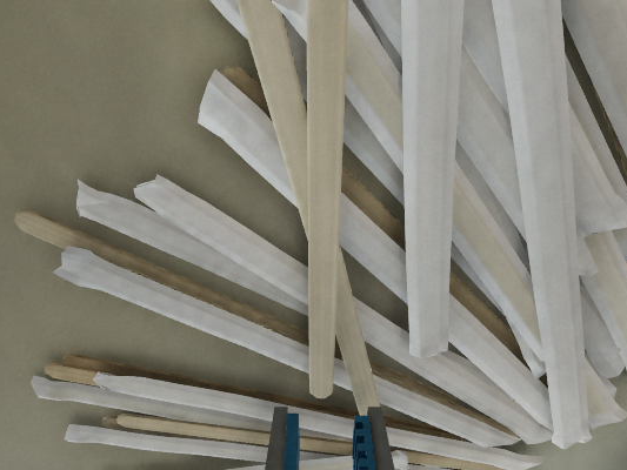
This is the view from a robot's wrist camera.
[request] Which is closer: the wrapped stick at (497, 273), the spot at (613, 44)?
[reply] Should be the spot at (613, 44).
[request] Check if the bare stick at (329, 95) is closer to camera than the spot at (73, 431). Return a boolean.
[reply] True
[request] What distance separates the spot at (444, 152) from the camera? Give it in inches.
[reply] Roughly 3.3 inches.
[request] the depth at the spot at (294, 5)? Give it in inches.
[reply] Its depth is about 2.8 inches.
